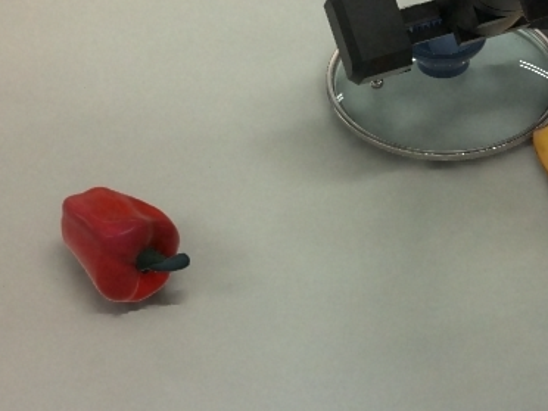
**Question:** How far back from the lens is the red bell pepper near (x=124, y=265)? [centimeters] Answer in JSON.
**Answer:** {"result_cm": 101.4}

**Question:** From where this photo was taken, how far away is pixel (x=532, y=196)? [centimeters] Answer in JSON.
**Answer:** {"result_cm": 109.0}

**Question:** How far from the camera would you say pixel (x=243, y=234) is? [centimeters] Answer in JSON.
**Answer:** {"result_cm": 108.5}

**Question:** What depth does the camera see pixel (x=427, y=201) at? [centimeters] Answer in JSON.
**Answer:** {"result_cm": 109.5}

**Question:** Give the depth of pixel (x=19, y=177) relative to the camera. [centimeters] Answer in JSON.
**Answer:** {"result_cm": 114.1}

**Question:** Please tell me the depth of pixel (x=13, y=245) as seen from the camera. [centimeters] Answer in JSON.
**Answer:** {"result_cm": 109.4}

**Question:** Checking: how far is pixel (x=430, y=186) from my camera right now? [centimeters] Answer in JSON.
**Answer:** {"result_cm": 110.5}

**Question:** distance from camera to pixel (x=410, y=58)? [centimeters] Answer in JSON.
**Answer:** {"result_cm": 102.9}

